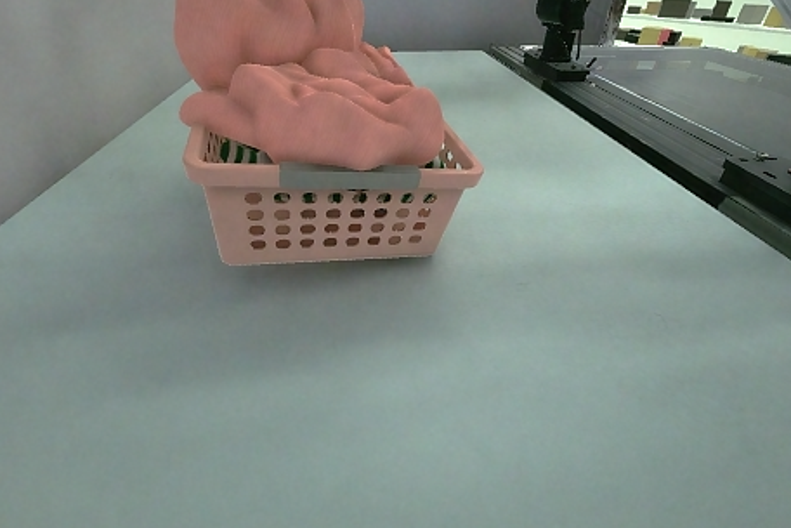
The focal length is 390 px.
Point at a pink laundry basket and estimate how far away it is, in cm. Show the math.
Location: (280, 235)
Edge pixels: (205, 193), (462, 193)
Apparent size = 462 - 205 = 257 px
Real size ~ 17.4 cm
Distance from the camera = focal length * real size / apparent size = 390 * 17.4 / 257 = 26.4 cm
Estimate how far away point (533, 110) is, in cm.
66.0
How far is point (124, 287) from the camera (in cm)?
30.0
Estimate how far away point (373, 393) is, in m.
0.228
